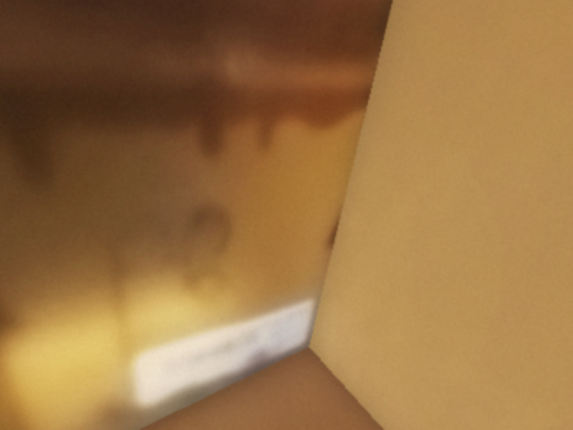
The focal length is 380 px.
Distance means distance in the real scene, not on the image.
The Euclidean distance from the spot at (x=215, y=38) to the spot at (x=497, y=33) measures 9.7 cm.
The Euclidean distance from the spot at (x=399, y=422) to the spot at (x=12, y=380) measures 17.7 cm.
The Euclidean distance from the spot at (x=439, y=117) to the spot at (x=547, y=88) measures 3.8 cm.
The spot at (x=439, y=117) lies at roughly 15.7 cm from the camera.
